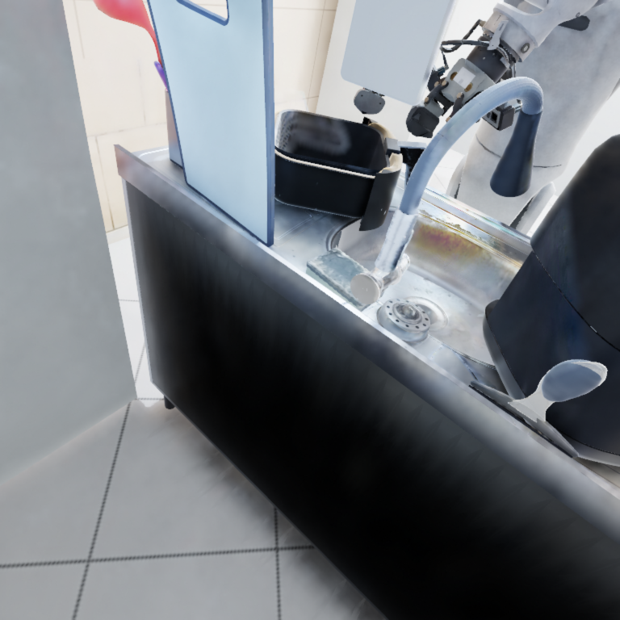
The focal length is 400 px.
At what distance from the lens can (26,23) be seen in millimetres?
565

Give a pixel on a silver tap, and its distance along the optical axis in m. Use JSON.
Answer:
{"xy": [372, 281], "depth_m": 0.446}

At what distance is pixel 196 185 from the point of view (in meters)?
0.71

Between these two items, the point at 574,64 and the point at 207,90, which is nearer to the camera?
the point at 207,90

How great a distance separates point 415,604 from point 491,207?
892mm

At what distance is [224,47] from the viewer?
462 millimetres

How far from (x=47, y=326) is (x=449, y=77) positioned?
93.6cm

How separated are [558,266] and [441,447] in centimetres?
27.4

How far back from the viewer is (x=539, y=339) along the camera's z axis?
46.6cm

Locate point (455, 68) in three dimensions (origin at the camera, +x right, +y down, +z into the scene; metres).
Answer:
(0.219, -0.363, 0.593)

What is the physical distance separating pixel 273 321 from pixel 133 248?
1.391ft

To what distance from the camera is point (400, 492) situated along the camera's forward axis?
0.65m

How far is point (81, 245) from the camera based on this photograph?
2.751 ft

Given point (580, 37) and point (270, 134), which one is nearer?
point (270, 134)

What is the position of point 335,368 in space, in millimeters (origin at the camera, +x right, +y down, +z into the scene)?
(39, 90, 611)

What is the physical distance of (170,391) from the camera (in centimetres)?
115.2

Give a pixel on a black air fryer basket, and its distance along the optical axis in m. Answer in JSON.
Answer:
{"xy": [301, 184], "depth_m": 0.723}

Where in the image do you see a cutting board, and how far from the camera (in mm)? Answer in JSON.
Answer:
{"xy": [219, 51], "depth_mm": 473}

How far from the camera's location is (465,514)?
1.874 feet

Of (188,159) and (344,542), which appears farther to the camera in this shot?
(344,542)
